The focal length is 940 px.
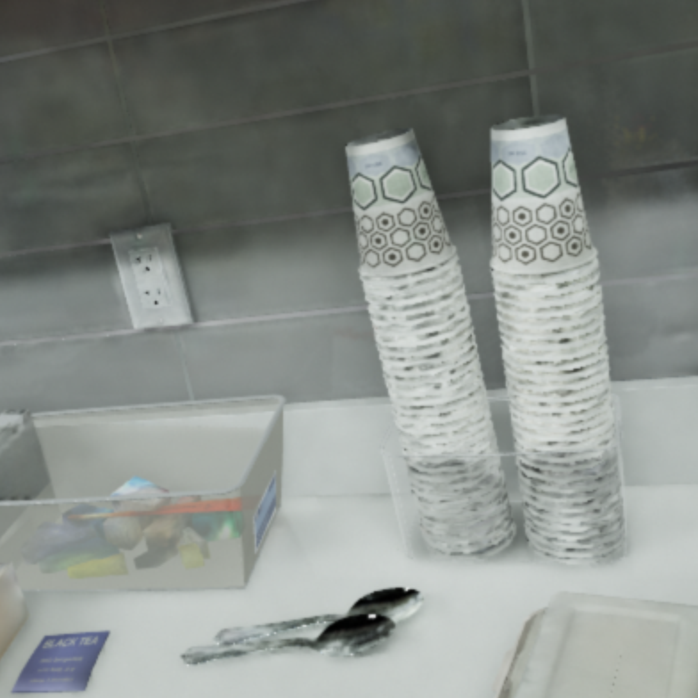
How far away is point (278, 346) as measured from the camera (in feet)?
3.309

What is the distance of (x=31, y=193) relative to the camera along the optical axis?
99.9 centimetres

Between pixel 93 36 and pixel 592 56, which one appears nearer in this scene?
pixel 592 56

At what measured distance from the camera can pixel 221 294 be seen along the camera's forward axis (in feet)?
3.277

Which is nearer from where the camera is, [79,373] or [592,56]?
[592,56]

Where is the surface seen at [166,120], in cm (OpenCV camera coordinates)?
(-18.7, -23.4, 93.6)

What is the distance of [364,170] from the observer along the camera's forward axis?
0.786 meters

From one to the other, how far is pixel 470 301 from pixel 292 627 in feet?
1.159

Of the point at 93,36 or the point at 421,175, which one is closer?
the point at 421,175

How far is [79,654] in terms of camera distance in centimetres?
84.8

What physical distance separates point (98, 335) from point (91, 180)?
0.180 m

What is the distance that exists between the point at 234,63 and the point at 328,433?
15.68 inches

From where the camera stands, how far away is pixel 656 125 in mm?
848

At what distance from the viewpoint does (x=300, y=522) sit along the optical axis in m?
1.003

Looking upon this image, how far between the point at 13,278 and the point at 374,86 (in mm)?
471

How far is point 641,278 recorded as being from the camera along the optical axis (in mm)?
904

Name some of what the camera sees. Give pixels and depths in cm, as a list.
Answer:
- translucent plastic bin (61, 526): 89.7 cm

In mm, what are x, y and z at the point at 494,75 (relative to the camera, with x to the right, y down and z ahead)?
(133, -251, 857)
